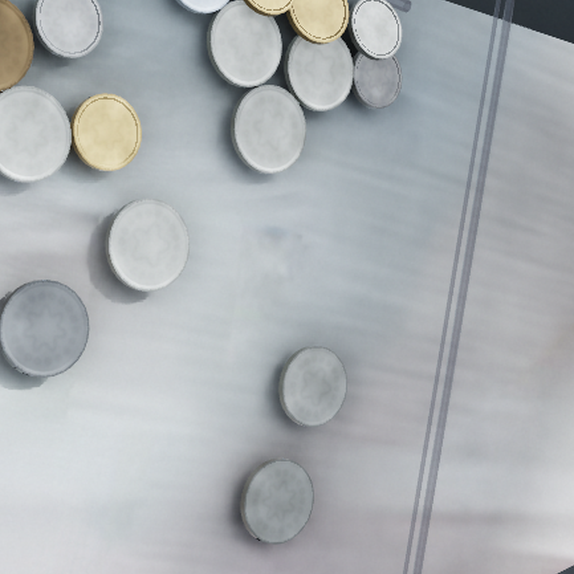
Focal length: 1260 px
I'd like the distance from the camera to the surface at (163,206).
340 mm.
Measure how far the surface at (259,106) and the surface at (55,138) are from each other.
64 mm.
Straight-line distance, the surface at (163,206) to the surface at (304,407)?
75 mm.
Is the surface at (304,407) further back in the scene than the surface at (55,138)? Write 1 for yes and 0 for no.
1
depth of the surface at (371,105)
381 mm.
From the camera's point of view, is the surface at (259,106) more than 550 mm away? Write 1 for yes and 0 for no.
0
